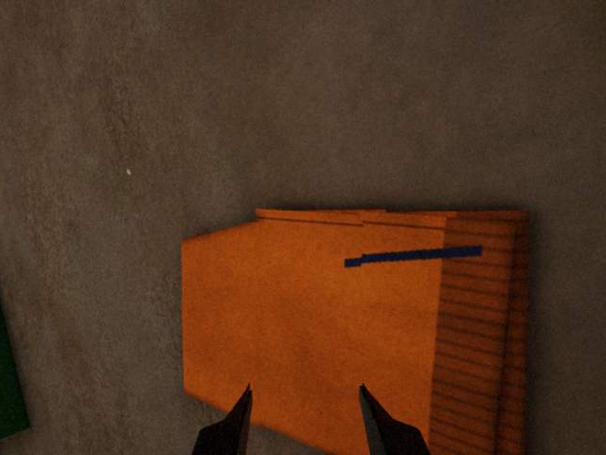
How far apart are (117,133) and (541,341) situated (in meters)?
0.389

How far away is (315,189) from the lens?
10.29 inches

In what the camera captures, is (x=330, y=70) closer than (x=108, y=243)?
Yes

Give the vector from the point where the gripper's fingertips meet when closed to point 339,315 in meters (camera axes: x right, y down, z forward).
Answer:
(0.021, -0.012, 0.081)

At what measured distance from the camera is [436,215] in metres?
0.208

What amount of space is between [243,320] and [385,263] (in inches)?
4.56

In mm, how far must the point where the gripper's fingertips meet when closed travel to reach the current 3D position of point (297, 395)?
111

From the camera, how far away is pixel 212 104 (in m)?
0.311

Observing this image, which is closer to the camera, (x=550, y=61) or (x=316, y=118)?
(x=550, y=61)

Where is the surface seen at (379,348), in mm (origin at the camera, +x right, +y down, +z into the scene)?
(43, 68, 222)

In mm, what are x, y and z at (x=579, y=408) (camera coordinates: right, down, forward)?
(130, 85, 187)

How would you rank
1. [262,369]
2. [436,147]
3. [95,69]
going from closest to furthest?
[436,147] → [262,369] → [95,69]

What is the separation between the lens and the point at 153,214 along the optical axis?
362 mm

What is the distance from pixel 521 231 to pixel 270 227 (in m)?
0.146

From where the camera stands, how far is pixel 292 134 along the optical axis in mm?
270

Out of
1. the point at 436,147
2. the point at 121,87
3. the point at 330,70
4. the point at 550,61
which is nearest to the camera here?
the point at 550,61

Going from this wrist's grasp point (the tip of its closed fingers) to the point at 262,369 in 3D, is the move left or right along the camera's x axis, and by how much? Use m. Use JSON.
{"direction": "left", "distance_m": 0.029}

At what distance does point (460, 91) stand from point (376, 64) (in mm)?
53

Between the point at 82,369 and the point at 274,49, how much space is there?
0.419 m

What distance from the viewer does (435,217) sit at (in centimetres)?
20.5

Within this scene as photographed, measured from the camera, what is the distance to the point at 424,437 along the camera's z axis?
211mm

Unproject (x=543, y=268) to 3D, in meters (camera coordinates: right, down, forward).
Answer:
(0.116, 0.020, 0.192)

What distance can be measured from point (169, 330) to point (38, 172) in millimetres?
303

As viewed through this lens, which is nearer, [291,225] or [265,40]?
[291,225]

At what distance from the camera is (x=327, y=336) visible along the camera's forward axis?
0.241m

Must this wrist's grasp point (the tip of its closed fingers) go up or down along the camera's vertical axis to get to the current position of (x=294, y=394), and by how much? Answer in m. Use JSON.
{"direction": "down", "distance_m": 0.045}

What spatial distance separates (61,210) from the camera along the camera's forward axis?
46.4 centimetres
